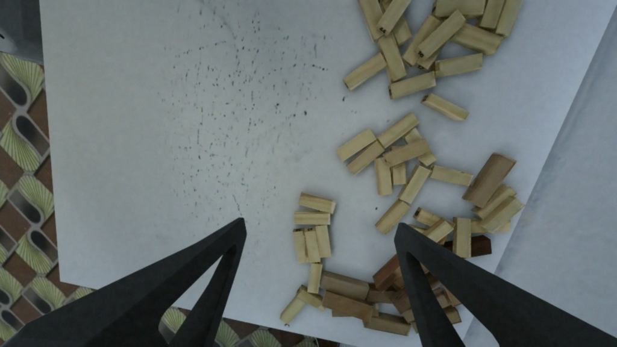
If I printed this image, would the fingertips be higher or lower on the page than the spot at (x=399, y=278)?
Higher.

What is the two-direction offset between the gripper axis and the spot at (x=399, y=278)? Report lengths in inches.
4.7 inches right and 7.2 inches down.

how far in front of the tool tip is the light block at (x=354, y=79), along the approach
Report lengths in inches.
6.9 inches.

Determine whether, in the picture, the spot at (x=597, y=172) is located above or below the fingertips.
Above.

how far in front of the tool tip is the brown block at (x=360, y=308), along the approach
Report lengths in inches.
2.9 inches.

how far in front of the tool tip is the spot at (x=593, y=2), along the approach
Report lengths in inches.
8.1 inches.

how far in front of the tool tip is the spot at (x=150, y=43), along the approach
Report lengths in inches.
7.9 inches.

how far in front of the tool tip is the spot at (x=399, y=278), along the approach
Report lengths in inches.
3.8 inches.

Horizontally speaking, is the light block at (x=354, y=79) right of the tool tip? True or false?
True.

